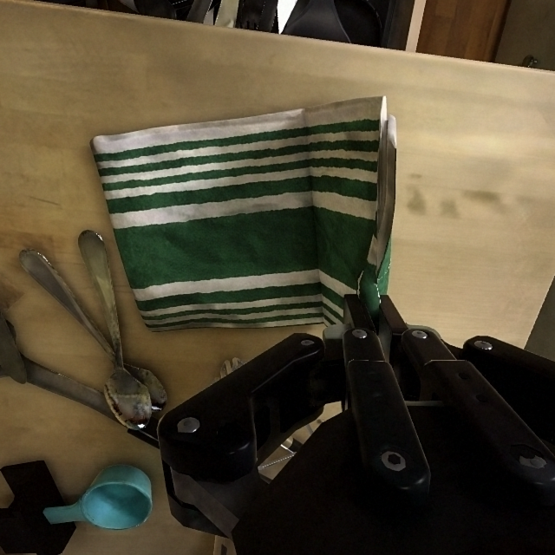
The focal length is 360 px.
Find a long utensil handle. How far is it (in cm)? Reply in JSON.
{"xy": [55, 382], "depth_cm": 34.8}
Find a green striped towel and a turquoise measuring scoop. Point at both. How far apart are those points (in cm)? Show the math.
Green striped towel: at (222, 241), depth ≈ 30.1 cm
Turquoise measuring scoop: at (129, 506), depth ≈ 40.7 cm
Gap in the image plane ≈ 31.1 cm
Depth gap = 40.7 − 30.1 = 10.6 cm
Distance = √(gap in the image plane² + depth gap²) = √(31.1² + 10.6²) = 32.9 cm
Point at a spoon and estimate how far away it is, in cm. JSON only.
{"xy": [30, 262], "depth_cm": 29.8}
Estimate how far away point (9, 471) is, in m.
0.383
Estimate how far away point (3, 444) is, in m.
0.378
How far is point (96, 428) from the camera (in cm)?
37.6
